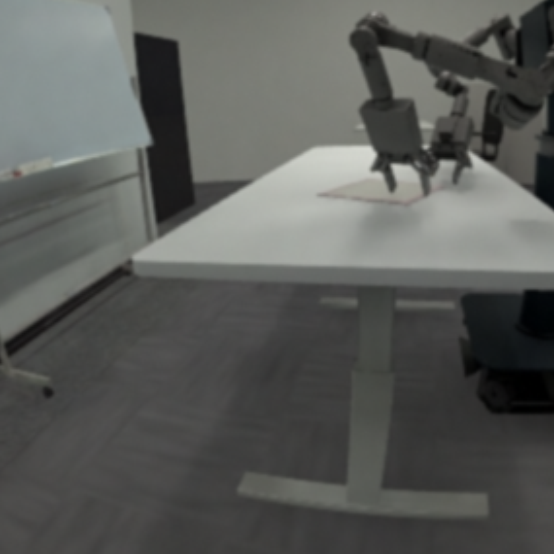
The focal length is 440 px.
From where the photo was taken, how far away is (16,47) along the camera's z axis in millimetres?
1498

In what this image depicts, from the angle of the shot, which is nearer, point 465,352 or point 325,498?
point 325,498

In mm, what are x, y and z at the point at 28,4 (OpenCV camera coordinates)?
(-1141, -1265, 1557)

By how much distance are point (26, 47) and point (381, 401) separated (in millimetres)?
1945

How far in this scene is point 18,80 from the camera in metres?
1.51

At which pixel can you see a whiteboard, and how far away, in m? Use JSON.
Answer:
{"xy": [32, 47], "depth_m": 1.582}

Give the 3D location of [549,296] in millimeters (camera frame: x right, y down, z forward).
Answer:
(844, 66, 1200)

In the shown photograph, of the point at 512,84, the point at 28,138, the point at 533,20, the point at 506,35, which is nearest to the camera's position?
the point at 512,84

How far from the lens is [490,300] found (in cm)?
152.9

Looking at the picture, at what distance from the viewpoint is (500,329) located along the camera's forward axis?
1.33 meters

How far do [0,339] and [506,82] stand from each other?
5.971 ft

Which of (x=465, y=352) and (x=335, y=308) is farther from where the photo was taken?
(x=335, y=308)

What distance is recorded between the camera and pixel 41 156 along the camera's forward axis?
161.0 centimetres

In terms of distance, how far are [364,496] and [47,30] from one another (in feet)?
7.38

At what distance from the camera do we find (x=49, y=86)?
1.68 meters

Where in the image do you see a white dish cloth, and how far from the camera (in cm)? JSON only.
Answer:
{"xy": [411, 191], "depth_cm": 95.2}

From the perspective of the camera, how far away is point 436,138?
40.25 inches

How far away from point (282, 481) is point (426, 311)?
1185mm

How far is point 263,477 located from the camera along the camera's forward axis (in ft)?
3.66
